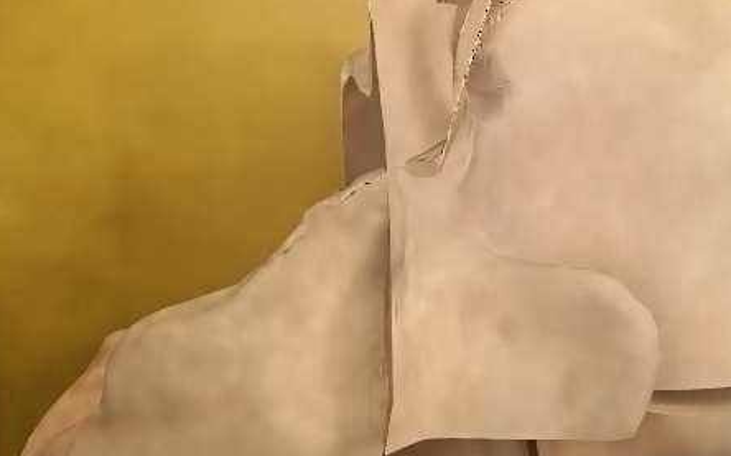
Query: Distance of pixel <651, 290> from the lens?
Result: 13.4 cm
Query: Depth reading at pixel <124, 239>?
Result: 23.8 cm
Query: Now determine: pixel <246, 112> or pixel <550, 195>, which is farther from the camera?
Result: Pixel <246, 112>
